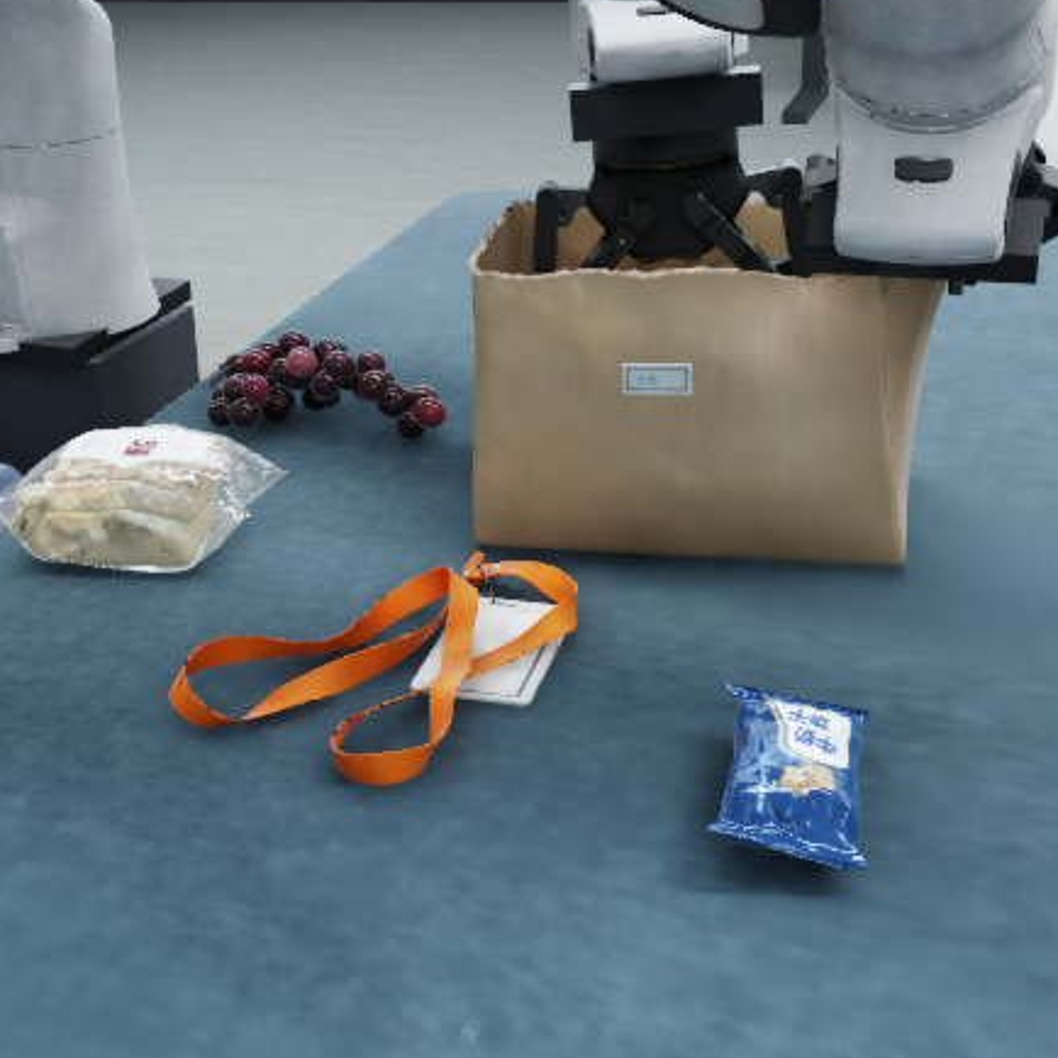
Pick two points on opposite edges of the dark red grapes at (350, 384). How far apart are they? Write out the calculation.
Real size ≈ 14.3 cm
Endpoints: (217, 375), (436, 391)
Apparent size = √((436 - 217)² + (391 - 375)²) = 220 px
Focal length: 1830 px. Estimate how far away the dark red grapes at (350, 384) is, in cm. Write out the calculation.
Distance = focal length · real size / apparent size = 1830 · 14.3 / 220 = 119.0 cm
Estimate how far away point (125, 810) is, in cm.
77.4
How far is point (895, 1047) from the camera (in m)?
0.613
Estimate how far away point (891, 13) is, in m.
0.656
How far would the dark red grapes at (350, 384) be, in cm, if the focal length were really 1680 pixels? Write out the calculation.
Distance = focal length · real size / apparent size = 1680 · 14.3 / 220 = 109.2 cm
